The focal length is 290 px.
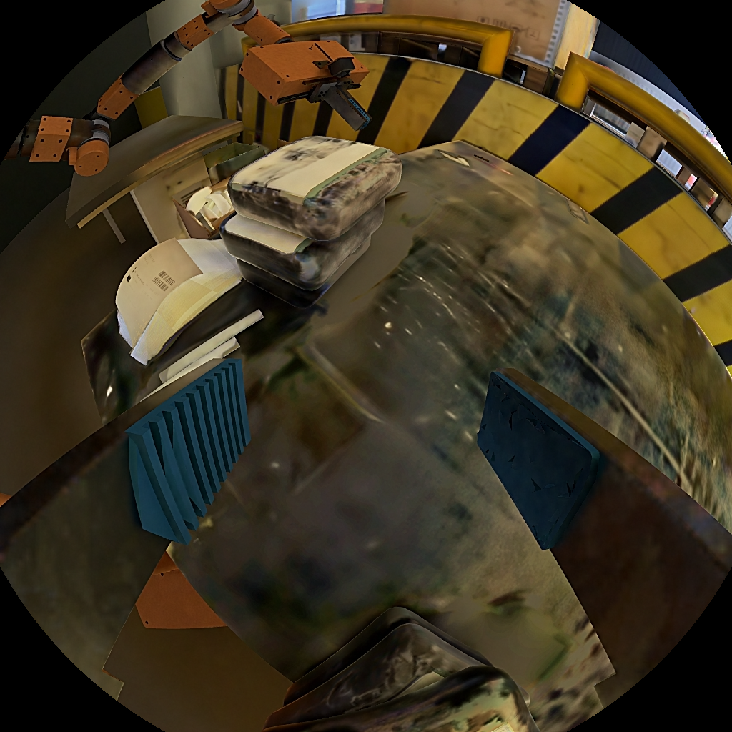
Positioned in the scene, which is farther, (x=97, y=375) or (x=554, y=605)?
(x=97, y=375)

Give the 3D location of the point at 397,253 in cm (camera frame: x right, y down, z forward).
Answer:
(4.7, -17.0, 41.1)

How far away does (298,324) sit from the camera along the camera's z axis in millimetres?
343

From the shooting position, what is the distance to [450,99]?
623 millimetres

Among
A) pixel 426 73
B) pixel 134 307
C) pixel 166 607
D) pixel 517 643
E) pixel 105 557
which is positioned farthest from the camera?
pixel 426 73

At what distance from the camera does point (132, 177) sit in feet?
2.205

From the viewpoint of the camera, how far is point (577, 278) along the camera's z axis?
0.431 meters

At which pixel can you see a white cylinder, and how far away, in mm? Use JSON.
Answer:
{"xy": [211, 344], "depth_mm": 313}

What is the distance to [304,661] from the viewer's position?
0.172 metres

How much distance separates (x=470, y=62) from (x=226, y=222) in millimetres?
1225

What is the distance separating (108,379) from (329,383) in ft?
1.070

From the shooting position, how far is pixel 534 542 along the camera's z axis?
0.236m

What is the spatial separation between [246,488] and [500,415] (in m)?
0.268

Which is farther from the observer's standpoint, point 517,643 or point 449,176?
point 449,176

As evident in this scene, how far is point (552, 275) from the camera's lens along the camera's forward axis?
42.3 centimetres

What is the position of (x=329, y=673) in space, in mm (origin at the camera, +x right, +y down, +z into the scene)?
(-31, 260, 141)

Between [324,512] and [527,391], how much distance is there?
0.812ft

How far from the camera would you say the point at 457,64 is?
60.8 centimetres
